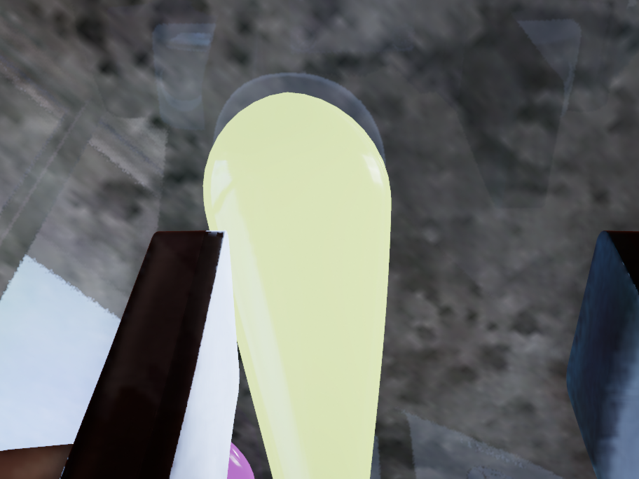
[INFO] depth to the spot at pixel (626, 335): 2.7 inches.
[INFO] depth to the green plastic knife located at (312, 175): 3.3 inches.
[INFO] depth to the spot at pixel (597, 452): 3.0 inches.
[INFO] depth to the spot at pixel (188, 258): 2.8 inches.
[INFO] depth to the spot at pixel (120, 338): 2.4 inches.
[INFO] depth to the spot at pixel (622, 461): 2.7 inches.
